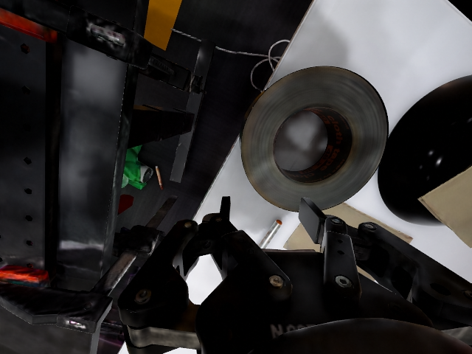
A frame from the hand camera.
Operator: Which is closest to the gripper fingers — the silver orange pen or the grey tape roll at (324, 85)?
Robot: the silver orange pen
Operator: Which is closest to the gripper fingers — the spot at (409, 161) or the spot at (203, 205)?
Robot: the spot at (203, 205)
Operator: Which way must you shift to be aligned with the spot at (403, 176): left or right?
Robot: right
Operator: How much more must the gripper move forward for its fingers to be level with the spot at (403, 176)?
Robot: 5.4 centimetres
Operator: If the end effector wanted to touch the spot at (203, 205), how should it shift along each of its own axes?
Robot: 7.0 centimetres left / 3.9 centimetres down / 7.8 centimetres forward
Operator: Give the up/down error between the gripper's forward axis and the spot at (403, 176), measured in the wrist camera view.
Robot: 0.9 centimetres up
